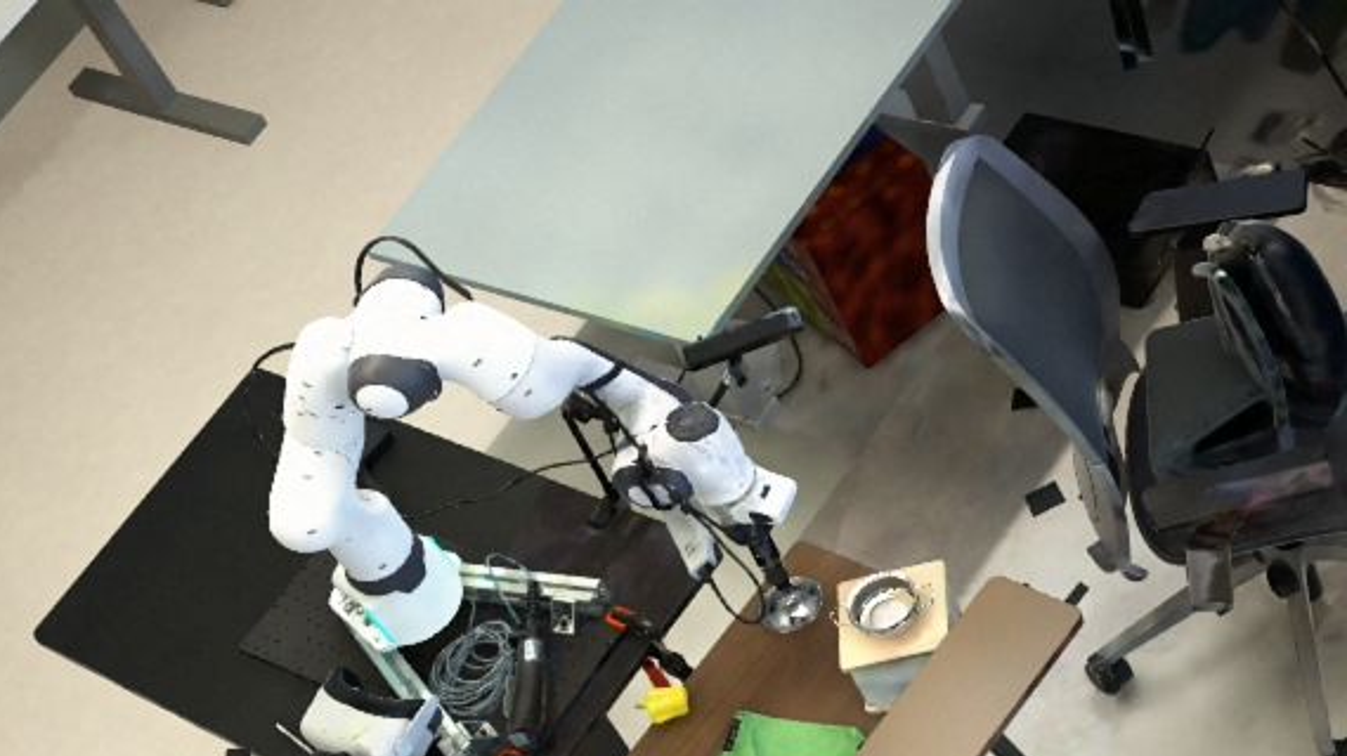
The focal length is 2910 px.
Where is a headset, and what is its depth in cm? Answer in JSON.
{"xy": [384, 728], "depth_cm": 406.2}
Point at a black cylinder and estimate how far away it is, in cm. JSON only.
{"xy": [523, 707], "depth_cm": 409.7}
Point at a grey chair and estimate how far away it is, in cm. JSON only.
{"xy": [1012, 287], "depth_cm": 410.0}
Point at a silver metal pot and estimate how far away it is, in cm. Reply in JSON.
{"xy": [873, 617], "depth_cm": 390.9}
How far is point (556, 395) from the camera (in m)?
3.779
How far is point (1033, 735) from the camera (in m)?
4.697
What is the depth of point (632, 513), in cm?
431.8
